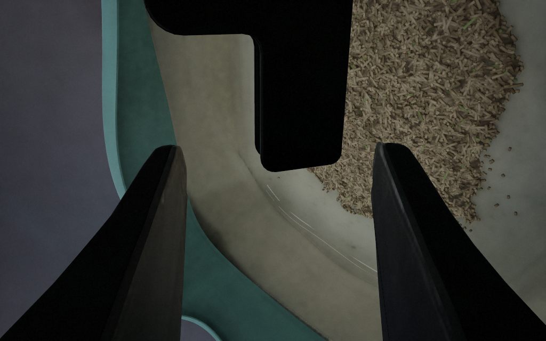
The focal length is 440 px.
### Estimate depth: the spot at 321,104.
approximately 0.104 m

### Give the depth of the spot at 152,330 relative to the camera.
approximately 0.081 m

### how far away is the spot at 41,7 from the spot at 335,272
approximately 0.408 m

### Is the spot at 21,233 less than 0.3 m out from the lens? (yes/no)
no

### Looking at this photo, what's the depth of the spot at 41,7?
approximately 0.443 m

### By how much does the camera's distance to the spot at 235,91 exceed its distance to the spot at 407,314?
approximately 0.316 m

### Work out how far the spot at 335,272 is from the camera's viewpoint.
approximately 0.467 m

